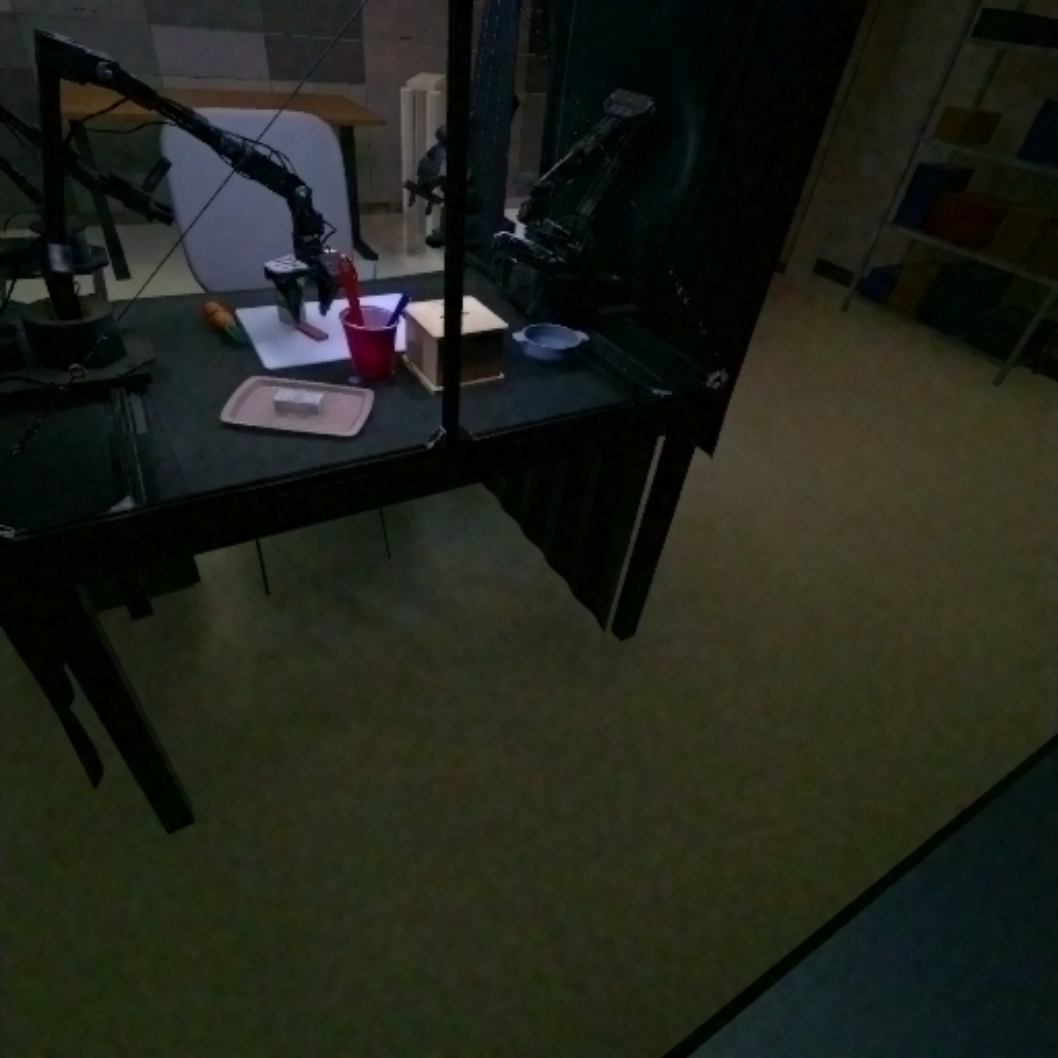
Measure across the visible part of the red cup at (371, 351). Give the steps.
Actual size ≈ 13.6 cm
Edges: (368, 306), (374, 381)
Size in pixels = √((374 − 368)² + (381 − 306)²) = 75 px
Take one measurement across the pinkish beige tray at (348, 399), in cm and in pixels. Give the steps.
Actual size ≈ 22.5 cm
Edges: (229, 398), (367, 413)
Size in pixels = √((367 − 229)² + (413 − 398)²) = 139 px
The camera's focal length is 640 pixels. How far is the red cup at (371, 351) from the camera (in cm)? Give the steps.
Distance = focal length × actual size / size in pixels = 640 × 13.6 / 75 = 116.1 cm
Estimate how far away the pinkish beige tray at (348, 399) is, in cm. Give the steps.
Distance = focal length × actual size / size in pixels = 640 × 22.5 / 139 = 103.6 cm
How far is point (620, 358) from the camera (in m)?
1.35
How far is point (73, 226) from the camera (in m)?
1.34
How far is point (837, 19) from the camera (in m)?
0.92
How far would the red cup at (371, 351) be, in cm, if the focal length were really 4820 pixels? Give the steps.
Distance = focal length × actual size / size in pixels = 4820 × 13.6 / 75 = 874.0 cm
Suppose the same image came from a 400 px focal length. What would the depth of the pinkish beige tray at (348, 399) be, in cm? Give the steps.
Distance = focal length × actual size / size in pixels = 400 × 22.5 / 139 = 64.7 cm
